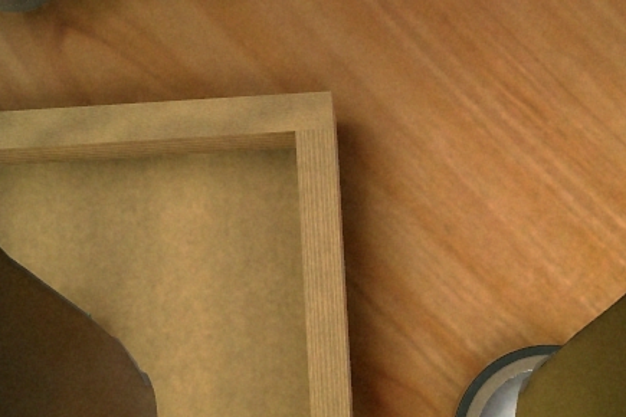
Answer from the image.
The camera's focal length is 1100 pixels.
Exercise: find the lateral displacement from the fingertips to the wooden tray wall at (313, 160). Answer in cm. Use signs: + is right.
-0.8

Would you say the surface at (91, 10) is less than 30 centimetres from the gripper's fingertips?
yep

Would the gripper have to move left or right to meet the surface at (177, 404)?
left

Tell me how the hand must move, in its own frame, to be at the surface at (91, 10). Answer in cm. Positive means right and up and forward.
-6.1, -1.7, 18.6

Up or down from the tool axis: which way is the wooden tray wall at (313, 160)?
down

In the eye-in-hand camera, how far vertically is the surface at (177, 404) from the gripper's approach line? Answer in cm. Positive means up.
-9.1

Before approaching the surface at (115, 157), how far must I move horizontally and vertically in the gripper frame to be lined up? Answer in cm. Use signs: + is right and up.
-5.3, -4.3

